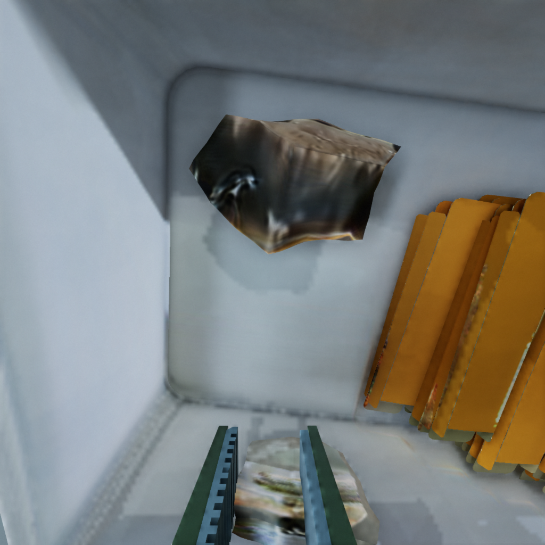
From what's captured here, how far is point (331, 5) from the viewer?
0.267ft

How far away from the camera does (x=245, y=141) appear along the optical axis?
89 millimetres

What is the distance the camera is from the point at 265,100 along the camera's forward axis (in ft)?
0.440

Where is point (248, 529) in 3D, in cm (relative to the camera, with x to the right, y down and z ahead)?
(-0.8, 8.6, 9.1)

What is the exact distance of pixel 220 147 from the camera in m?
0.092

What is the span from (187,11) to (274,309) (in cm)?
13.8

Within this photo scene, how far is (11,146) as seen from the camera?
0.228 ft

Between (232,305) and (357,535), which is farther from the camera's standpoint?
(232,305)

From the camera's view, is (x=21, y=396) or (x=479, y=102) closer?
(x=21, y=396)

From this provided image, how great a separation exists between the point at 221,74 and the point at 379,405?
0.697 ft

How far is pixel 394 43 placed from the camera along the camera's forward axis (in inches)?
3.78

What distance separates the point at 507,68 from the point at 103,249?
16.9cm

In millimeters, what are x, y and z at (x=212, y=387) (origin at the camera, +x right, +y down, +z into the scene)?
(-41, 78, 187)

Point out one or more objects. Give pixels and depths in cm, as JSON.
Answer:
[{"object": "dark brown rock", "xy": [297, 191], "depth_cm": 9.2}]

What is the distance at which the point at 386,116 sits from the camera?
13.6 cm

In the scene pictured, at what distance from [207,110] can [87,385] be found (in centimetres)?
13.6

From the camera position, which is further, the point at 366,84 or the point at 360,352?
the point at 360,352

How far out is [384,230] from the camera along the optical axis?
153 mm
